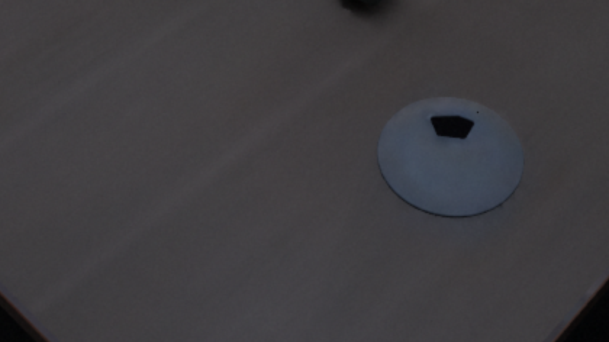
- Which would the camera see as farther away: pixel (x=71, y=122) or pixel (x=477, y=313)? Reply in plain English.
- Pixel (x=71, y=122) is the more distant one.
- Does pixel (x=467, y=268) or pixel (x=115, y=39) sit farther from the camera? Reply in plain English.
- The farther one is pixel (x=115, y=39).
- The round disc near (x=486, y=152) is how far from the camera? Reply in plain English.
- About 488 mm.
